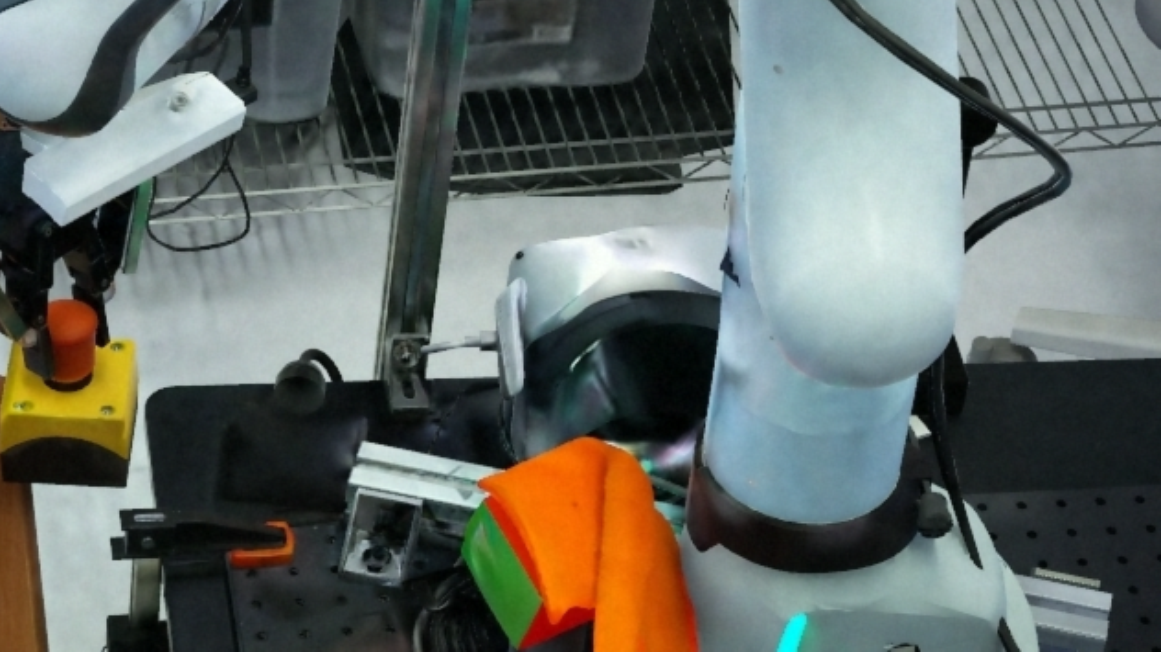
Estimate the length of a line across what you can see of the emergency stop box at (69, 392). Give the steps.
Actual size ≈ 11.3 cm
Edge pixels: (64, 484), (75, 299)
Apparent size = √((75 − 64)² + (484 − 299)²) = 185 px
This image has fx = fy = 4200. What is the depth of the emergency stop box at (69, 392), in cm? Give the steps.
Depth = focal length × actual size ÷ apparent size = 4200 × 11.3 ÷ 185 = 256.5 cm
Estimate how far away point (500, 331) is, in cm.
252.0
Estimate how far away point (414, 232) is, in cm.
259.1
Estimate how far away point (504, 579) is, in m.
2.361
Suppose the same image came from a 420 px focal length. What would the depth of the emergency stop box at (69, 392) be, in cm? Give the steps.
Depth = focal length × actual size ÷ apparent size = 420 × 11.3 ÷ 185 = 25.7 cm
